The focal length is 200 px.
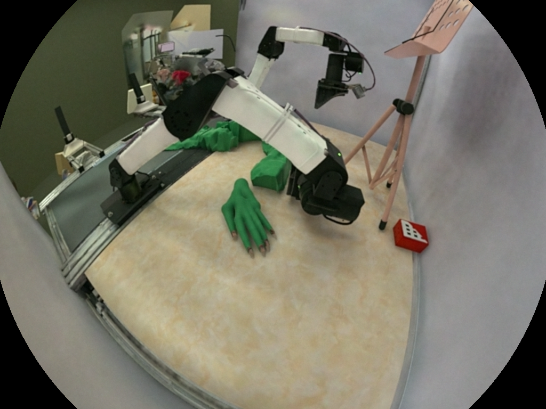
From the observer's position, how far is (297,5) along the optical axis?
0.615 m

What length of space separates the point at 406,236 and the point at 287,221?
306 mm

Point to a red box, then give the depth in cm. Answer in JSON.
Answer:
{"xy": [416, 237], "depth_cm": 39.7}

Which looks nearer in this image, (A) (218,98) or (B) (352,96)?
(A) (218,98)

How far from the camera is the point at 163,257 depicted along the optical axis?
36.8cm

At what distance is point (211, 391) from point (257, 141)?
2.562ft

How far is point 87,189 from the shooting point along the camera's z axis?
1.608 ft

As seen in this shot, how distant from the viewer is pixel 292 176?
46.6 centimetres

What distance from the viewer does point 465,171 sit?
0.289 meters

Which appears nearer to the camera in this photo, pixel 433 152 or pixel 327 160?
pixel 327 160

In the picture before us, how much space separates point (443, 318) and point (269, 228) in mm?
420

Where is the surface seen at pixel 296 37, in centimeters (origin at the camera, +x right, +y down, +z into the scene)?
(8.0, -57.8, 49.5)

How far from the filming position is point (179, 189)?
1.714 ft

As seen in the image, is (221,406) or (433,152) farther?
(433,152)

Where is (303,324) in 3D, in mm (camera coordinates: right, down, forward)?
(54, 213, 298)

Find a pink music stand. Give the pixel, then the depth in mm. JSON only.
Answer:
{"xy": [421, 47], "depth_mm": 155}

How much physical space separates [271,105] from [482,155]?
1.454 ft

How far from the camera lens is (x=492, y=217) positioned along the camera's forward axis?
0.594 feet

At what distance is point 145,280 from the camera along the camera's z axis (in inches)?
12.68
